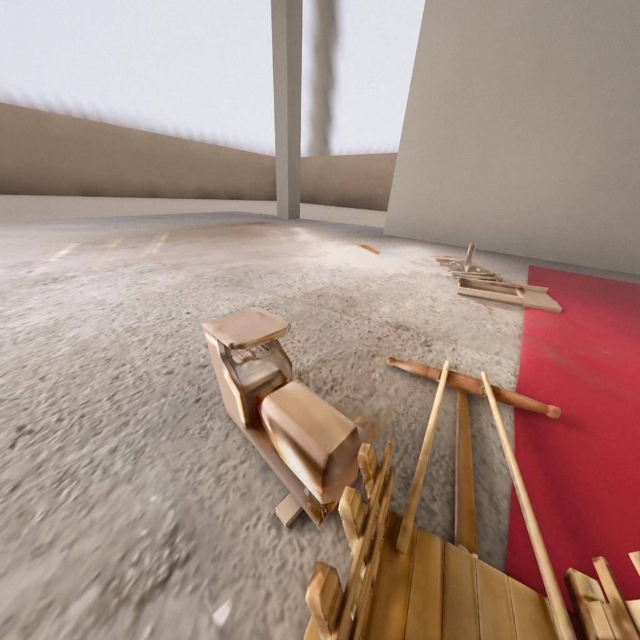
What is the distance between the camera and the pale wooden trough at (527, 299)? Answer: Approximately 99.4 cm.
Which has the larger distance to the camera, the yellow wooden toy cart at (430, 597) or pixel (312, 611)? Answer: Probably the yellow wooden toy cart at (430, 597).
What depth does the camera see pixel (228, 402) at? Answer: Around 39.3 cm.
